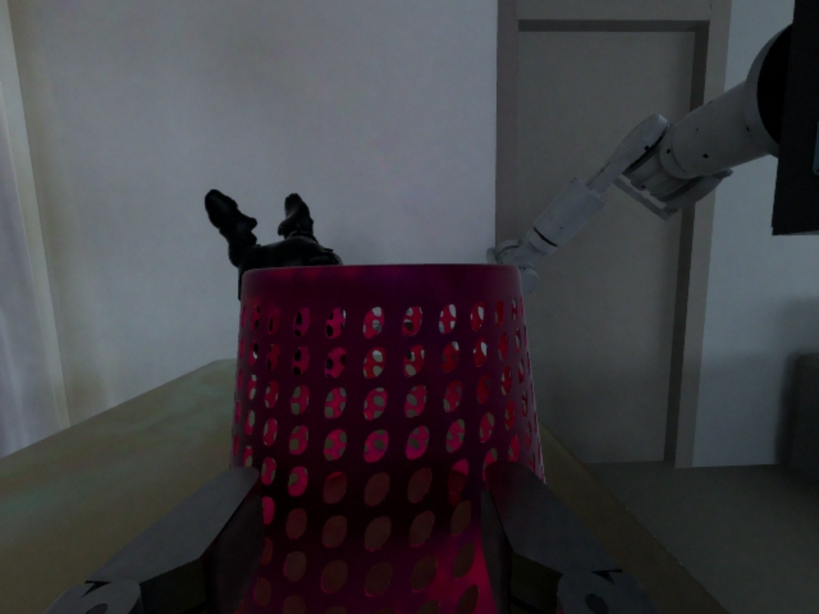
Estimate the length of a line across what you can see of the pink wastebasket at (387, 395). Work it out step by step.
Actual size ≈ 15.1 cm
Edges: (387, 265), (387, 607)
Size in the image = 607 − 265 = 342 px
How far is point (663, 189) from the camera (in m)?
0.596
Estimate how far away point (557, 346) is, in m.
1.463
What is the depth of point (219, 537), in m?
0.100
